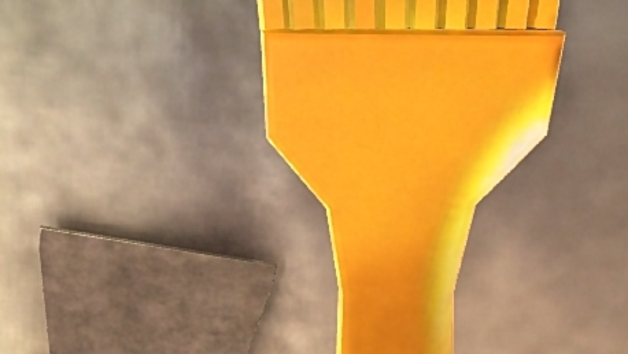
depth reading for point 494,268 - 14.9 cm
point 139,343 distance from viewpoint - 14.6 cm
farther from viewpoint point 204,66 vs point 421,196 - point 204,66
depth to point 457,2 - 8.7 cm
depth to point 177,236 - 14.5 cm
